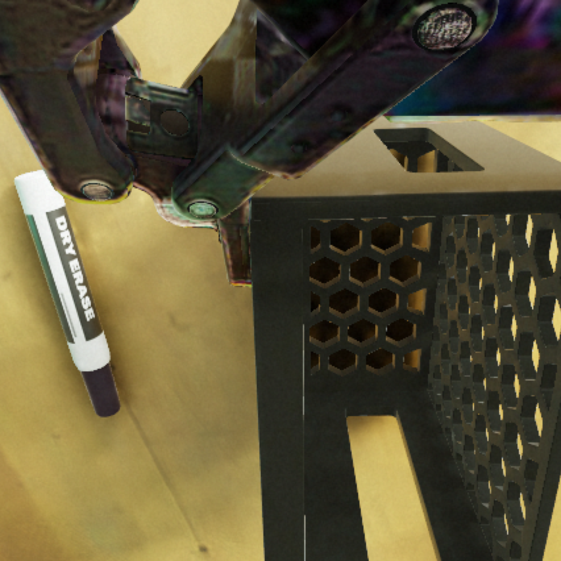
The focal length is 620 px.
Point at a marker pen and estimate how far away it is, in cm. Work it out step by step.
Position in the image: (74, 289)
Edge pixels: (32, 172), (98, 368)
Size in the image = √((98 - 32)² + (368 - 172)²) = 207 px
Real size ≈ 9.2 cm
Depth = focal length × real size / size in the image = 620 × 9.2 / 207 = 27.6 cm
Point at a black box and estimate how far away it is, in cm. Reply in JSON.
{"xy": [472, 162], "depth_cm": 16.4}
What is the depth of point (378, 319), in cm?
28.4
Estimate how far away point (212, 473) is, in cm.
33.8
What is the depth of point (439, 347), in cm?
28.6
